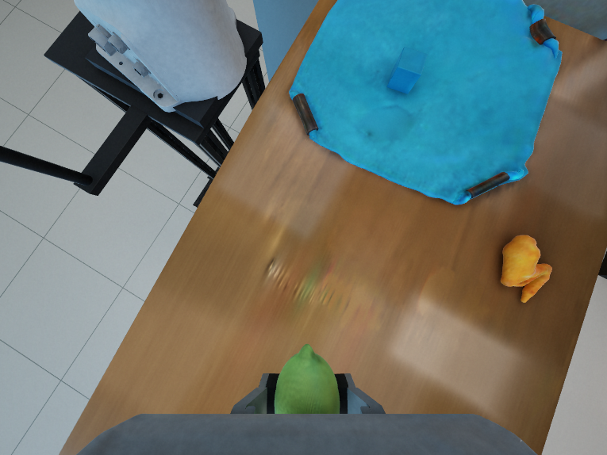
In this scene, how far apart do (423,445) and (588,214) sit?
34.6 centimetres

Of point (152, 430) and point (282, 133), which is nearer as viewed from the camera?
point (152, 430)

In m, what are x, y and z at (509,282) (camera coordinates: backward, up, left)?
(-0.203, -0.060, -0.228)

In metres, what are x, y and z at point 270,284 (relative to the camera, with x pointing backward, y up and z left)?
(-0.212, -0.066, 0.038)

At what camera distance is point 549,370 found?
206 mm

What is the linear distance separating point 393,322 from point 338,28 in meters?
0.379

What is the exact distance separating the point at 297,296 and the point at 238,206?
0.127 metres

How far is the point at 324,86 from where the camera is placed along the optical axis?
235mm

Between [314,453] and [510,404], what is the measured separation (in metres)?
0.272

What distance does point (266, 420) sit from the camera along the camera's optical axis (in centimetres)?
9.4

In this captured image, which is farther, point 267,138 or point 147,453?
point 267,138

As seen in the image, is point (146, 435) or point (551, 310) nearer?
point (146, 435)

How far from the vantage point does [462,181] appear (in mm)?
224

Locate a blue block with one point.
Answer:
(409,70)

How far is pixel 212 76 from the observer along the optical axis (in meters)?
0.245

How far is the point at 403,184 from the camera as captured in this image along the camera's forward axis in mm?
223

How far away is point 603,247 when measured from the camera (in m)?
0.220

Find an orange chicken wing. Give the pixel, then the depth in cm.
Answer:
[524,260], 19.5 cm

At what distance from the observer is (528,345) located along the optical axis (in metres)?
0.208
